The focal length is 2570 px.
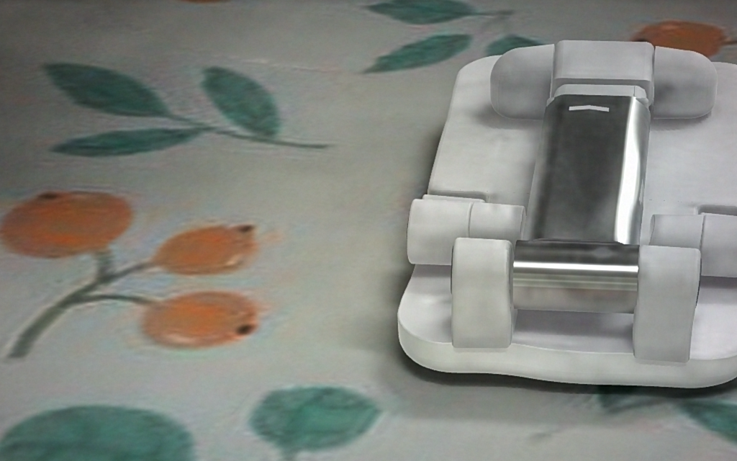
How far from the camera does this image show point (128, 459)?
450mm

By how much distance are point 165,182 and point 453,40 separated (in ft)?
0.32

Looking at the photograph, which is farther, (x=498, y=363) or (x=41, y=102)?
(x=41, y=102)

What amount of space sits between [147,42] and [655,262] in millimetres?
199

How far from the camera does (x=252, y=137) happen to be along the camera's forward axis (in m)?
0.57

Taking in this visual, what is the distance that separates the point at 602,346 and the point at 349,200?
0.307ft

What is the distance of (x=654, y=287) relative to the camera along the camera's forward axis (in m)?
0.45

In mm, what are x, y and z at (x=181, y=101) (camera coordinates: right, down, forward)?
(-42, -29, 584)

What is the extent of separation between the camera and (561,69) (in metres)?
0.53

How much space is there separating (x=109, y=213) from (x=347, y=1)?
0.402ft

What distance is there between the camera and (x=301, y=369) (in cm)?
47.6

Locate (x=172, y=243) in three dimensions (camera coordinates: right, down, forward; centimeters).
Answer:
(-4.0, 0.3, 52.3)

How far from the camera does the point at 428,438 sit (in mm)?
454

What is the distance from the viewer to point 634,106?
50.9 centimetres

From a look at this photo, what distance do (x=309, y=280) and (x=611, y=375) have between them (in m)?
0.07

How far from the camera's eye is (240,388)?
0.47 meters

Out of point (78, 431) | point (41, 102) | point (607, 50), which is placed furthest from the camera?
point (41, 102)

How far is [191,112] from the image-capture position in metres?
0.58

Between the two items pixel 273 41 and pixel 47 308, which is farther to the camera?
pixel 273 41

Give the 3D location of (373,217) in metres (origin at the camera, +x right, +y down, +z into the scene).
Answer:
(0.001, -0.003, 0.530)

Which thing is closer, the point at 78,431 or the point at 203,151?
the point at 78,431

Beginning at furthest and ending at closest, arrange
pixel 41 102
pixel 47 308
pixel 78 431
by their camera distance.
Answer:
1. pixel 41 102
2. pixel 47 308
3. pixel 78 431

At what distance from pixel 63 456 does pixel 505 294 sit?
0.08 meters
